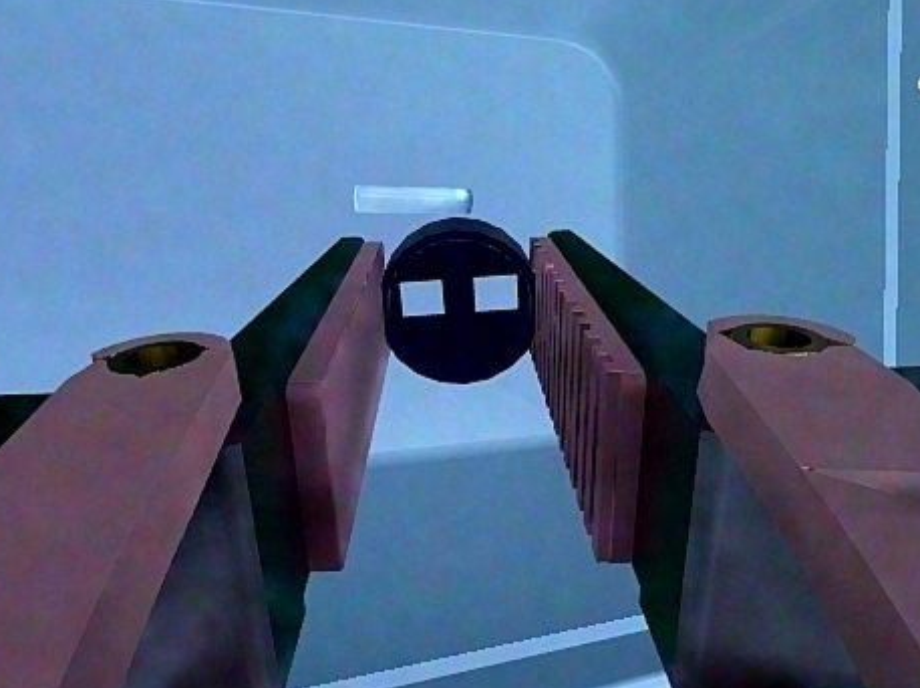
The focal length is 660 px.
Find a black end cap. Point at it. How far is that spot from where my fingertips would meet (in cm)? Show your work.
Where the fingertips would meet: at (458, 298), depth ~ 10.8 cm
Black end cap: at (439, 351), depth ~ 11.2 cm
Forward = object depth - fingertip depth = 11.2 - 10.8 = 0.4 cm
Right of the fingertips ~ -0.3 cm
Down from the fingertips ~ 0.9 cm
Straight-line distance = sqrt(forward**2 + right**2 + down**2) = sqrt(0.4**2 + (-0.3)**2 + 0.9**2) = 1.0 cm
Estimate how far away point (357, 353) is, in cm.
7.4
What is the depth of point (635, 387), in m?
0.054
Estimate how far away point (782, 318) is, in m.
0.048
